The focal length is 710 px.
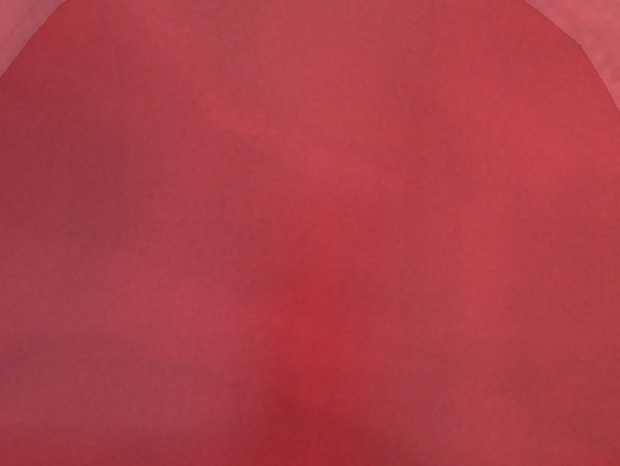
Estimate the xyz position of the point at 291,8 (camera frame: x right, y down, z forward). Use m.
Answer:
(-0.002, -0.027, 0.085)

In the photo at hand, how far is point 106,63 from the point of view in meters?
0.09

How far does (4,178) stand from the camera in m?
0.08

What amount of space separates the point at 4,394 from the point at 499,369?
2.28 inches

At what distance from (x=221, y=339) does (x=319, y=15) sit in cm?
4.0

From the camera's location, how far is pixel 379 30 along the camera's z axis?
85 mm

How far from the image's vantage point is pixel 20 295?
8.3cm

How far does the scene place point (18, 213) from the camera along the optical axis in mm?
84

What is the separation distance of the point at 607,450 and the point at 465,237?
30mm

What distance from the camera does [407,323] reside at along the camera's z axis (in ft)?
0.27

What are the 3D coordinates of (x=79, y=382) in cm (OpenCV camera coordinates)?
(-2.7, 1.7, 8.3)

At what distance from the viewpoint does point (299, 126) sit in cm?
8.4

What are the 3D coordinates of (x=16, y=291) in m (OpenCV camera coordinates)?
(-0.034, 0.007, 0.083)

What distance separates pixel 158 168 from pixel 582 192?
0.165 ft

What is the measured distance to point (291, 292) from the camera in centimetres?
8.3

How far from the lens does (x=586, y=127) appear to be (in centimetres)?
8.4

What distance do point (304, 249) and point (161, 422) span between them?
26mm
